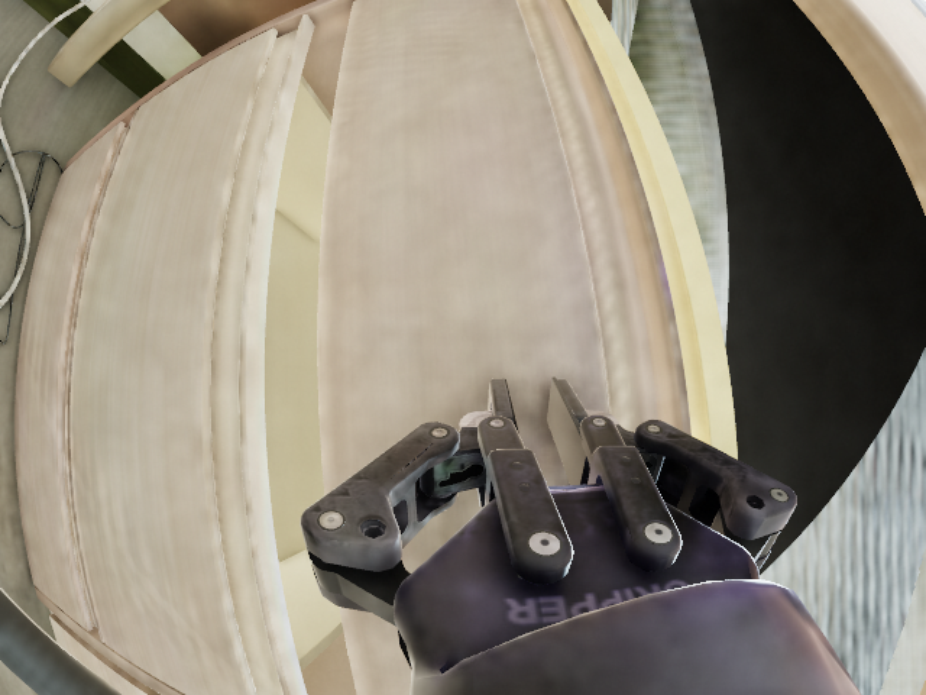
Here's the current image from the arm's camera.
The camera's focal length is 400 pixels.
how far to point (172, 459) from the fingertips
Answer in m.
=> The gap between the jaw tips and point (172, 459) is about 0.228 metres.
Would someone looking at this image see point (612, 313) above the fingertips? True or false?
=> True.
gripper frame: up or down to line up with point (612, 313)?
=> In the gripper's own frame, the vertical direction toward point (612, 313) is up.
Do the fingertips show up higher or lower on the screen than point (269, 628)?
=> The fingertips are higher in the image.
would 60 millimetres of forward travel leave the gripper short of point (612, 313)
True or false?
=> False
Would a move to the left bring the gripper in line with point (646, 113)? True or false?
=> False
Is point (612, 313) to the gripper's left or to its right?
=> Measured against the claw, point (612, 313) lies right.
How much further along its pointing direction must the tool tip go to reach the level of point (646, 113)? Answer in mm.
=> Ignoring sideways offset, point (646, 113) is ahead of the fingertips along the gripper's pointing direction by 71 millimetres.
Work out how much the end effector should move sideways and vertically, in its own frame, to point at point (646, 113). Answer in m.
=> The in-plane displacement from the gripper axis to point (646, 113) amounts to 0.079 metres right and 0.144 metres up.
